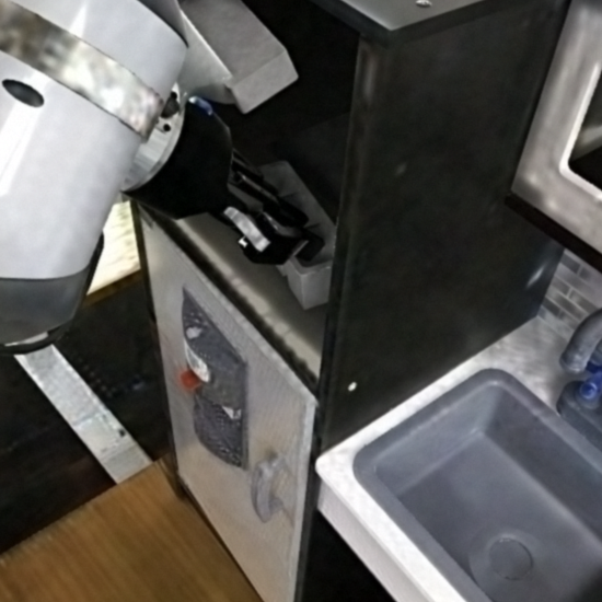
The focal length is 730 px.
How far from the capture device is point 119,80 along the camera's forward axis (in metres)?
0.30

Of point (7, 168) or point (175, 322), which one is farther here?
point (175, 322)

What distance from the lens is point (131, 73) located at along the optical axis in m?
0.30

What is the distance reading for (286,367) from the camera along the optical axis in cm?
58.1

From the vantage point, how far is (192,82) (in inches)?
16.89

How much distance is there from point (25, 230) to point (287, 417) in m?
0.35

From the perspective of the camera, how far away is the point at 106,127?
0.988ft

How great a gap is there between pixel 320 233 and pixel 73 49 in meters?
0.34

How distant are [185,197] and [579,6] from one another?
0.840 feet

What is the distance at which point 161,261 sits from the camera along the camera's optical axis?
2.360 feet

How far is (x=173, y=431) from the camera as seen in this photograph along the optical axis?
3.233 ft

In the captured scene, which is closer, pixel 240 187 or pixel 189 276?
pixel 240 187

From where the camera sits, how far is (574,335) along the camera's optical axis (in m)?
0.53

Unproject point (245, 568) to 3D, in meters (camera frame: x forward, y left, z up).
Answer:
(0.959, 0.073, -0.355)

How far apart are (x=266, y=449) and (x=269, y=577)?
269mm

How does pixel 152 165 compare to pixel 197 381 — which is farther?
pixel 197 381

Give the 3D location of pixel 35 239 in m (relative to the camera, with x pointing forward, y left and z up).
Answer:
(0.293, 0.105, 0.024)
